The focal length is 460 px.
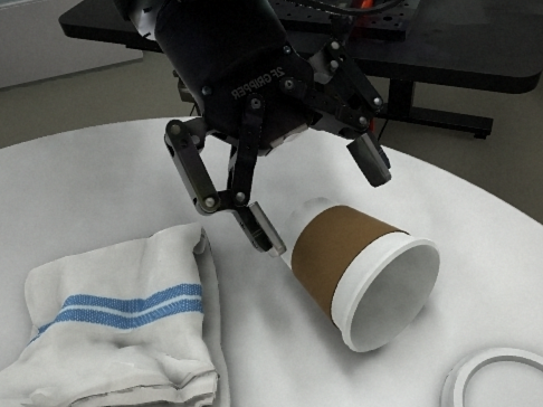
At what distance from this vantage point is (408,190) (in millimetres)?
409

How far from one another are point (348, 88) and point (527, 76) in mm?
221

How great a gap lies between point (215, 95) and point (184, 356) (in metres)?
0.173

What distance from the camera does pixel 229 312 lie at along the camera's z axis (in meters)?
0.350

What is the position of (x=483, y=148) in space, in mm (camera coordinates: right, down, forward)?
(710, -185, 1505)

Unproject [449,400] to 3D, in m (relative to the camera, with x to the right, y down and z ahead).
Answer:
(0.110, 0.122, 0.270)

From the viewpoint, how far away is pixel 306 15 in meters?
0.543

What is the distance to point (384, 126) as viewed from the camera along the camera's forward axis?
64.09 inches

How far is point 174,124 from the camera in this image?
0.277 metres

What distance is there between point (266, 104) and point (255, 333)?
16.4cm

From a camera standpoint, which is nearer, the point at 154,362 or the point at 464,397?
the point at 464,397

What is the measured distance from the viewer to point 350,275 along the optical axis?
27.3 centimetres

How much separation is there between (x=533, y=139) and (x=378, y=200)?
1363 millimetres

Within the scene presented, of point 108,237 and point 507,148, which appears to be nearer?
point 108,237

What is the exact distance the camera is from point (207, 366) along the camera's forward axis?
0.974ft

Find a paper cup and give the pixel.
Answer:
[345,283]

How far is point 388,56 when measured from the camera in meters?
0.483

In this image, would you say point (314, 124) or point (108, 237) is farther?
point (108, 237)
